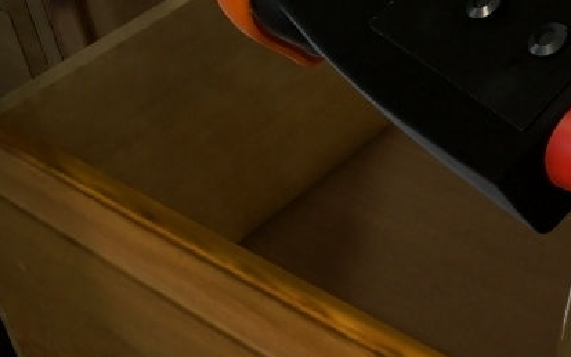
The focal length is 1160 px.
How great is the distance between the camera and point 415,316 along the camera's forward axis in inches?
22.93

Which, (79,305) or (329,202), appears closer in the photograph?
(79,305)

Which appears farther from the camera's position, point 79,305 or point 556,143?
point 79,305

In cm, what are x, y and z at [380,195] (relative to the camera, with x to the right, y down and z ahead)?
(5.5, 1.0, 66.3)

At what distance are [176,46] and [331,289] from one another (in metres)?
0.15

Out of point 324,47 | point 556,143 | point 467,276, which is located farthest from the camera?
point 467,276

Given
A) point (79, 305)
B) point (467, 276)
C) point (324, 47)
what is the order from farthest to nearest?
point (467, 276) → point (79, 305) → point (324, 47)

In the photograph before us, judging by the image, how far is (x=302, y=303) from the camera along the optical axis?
0.36m

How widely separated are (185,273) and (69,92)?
161 mm

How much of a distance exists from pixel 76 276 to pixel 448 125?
0.29 m

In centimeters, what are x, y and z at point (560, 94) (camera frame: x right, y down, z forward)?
(4.4, -1.3, 18.4)

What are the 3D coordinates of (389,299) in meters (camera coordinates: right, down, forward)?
(0.053, 0.062, 0.595)

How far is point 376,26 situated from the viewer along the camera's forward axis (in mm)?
215

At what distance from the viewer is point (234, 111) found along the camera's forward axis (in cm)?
61.1

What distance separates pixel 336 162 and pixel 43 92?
22.3 cm

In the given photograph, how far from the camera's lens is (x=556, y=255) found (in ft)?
1.97

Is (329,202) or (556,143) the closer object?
(556,143)

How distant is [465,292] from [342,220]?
92 mm

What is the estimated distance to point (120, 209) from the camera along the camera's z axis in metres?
0.41

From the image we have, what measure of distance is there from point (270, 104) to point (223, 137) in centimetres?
3.6

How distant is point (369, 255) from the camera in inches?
24.57

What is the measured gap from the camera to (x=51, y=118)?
1.724ft

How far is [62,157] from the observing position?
0.45m
